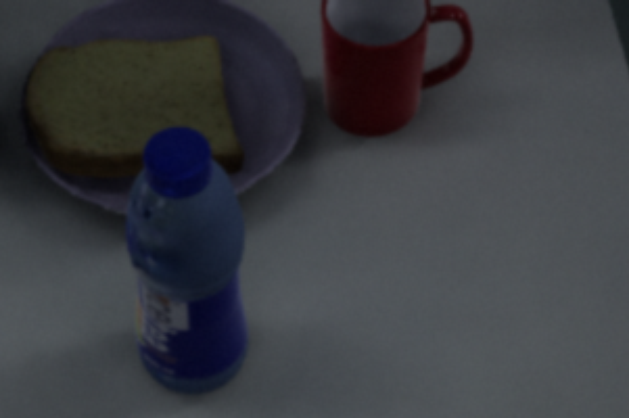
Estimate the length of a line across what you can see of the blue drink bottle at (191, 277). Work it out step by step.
True span ~ 6.3 cm
Endpoints: (138, 283), (240, 273)
Apparent span = sqrt((240 - 138)**2 + (283 - 273)**2) = 102 px
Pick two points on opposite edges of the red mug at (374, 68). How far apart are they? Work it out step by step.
True span ~ 10.0 cm
Endpoints: (321, 68), (463, 68)
Apparent span = 463 - 321 = 142 px
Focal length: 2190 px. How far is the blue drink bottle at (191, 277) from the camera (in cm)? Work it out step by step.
Distance from the camera = focal length * true span / apparent span = 2190 * 6.3 / 102 = 135.3 cm
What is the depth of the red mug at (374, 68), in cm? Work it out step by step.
Distance from the camera = focal length * true span / apparent span = 2190 * 10.0 / 142 = 154.2 cm
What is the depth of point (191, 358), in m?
1.381
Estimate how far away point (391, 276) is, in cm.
146.4
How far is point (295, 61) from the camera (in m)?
1.532
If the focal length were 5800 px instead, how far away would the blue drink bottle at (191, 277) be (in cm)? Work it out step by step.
Distance from the camera = focal length * true span / apparent span = 5800 * 6.3 / 102 = 358.2 cm
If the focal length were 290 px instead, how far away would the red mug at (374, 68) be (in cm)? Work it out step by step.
Distance from the camera = focal length * true span / apparent span = 290 * 10.0 / 142 = 20.4 cm
